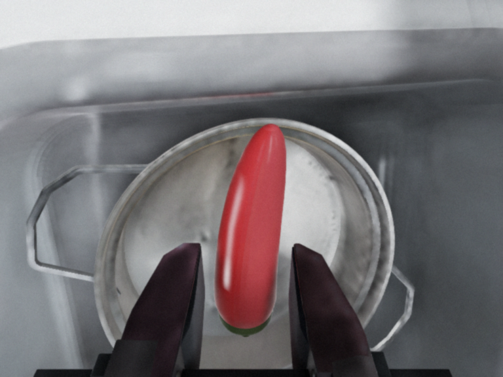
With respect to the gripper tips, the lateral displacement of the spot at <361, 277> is four centimetres to the right.
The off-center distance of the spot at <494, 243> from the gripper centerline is nine centimetres to the right.
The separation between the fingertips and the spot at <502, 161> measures nine centimetres.
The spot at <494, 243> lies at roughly fourteen centimetres from the camera.
